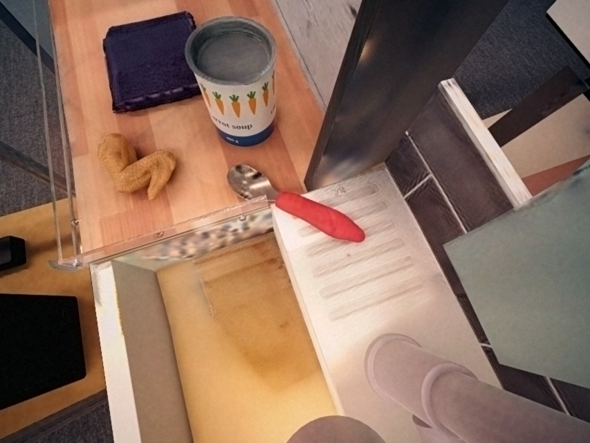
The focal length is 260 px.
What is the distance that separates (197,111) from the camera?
264mm

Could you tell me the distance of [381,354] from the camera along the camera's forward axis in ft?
0.628

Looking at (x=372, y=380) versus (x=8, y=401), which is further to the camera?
(x=8, y=401)

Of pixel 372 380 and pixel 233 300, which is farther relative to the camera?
pixel 233 300

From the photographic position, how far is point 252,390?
0.280 m

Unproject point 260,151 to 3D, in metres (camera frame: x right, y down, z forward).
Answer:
(-0.034, -0.067, 0.254)

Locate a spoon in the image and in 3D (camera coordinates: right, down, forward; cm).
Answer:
(333, 223), at (3.1, 0.2, 22.1)

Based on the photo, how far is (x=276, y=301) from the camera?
0.309 m

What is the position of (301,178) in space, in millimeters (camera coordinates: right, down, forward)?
(5, -40, 248)

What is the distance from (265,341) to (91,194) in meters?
0.227

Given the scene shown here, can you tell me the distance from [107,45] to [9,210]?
0.814 metres

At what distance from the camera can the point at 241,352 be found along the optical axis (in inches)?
11.41

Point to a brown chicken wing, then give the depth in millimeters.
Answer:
(162,165), 226 millimeters

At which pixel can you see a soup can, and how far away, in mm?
[234,116], 212 mm

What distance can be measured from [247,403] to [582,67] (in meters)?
1.590

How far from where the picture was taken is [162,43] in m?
0.268

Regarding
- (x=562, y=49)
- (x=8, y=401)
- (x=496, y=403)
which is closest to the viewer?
(x=496, y=403)

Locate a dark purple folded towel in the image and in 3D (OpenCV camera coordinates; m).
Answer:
(150,81), at (-0.141, -0.136, 0.253)

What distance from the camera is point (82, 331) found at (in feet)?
1.691

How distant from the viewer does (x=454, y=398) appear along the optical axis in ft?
0.386

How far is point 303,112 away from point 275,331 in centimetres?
24.0
